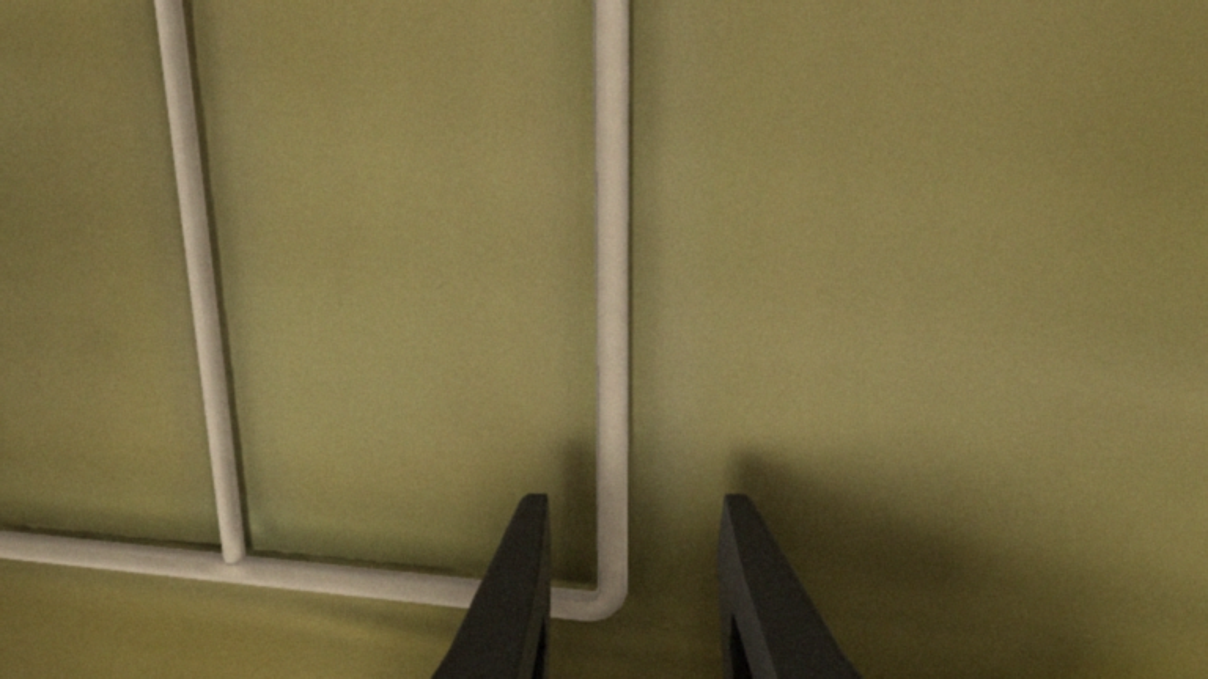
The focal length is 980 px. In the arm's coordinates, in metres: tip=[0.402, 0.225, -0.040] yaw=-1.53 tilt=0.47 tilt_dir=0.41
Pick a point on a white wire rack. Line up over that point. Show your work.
White wire rack: pixel (29, 544)
Going straight down, the gripper lands at: (649, 474)
Offset right in the picture ≈ -0.104 m
Offset up in the picture ≈ -0.020 m
Picture right, in the arm's axes = (cos(yaw), sin(yaw)) = (cos(-1.53), sin(-1.53)) = (0.041, -0.999)
Picture up, in the arm's axes = (-sin(yaw), cos(yaw)) = (0.999, 0.041)
Move = offset right × picture right + offset up × picture up = -0.104 × (0.041, -0.999) + (-0.020) × (0.999, 0.041) = (-0.024, 0.103) m
New position = tip + move = (0.402, 0.225) + (-0.024, 0.103) = (0.378, 0.328) m
Distance to move = √((-0.024)² + 0.103²) = 0.106 m
Lined up to begin with (within 0.02 m)? 0.106 ≥ 0.02, so no
